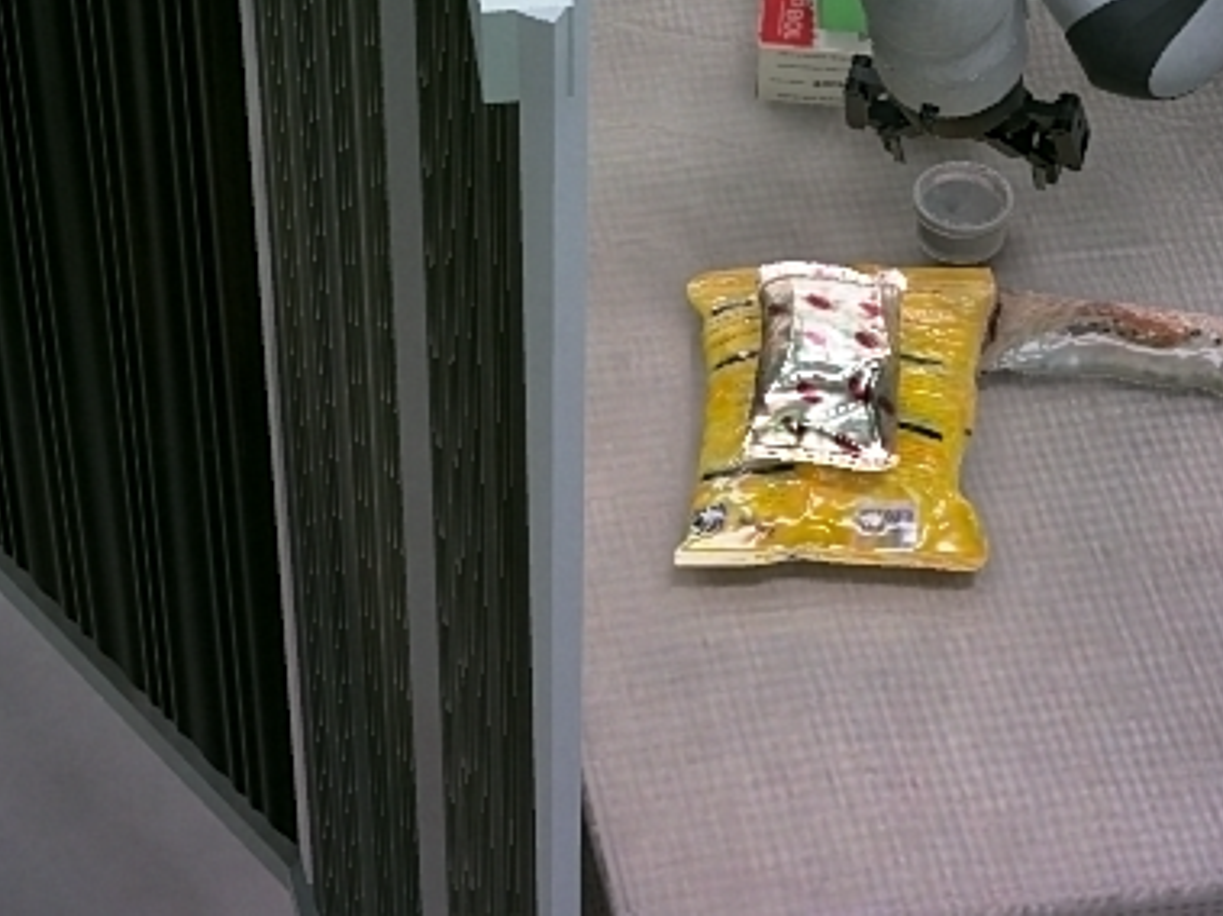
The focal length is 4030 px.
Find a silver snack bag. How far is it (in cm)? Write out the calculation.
Position in the image: (850, 420)
Endpoints: (758, 361), (900, 370)
Apparent size = sqrt((900 - 758)**2 + (370 - 361)**2) = 142 px
True size ~ 8.2 cm
Depth = focal length * true size / apparent size = 4030 * 8.2 / 142 = 232.7 cm
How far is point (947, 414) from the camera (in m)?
2.35
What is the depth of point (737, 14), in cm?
266.8
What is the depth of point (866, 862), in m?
2.17
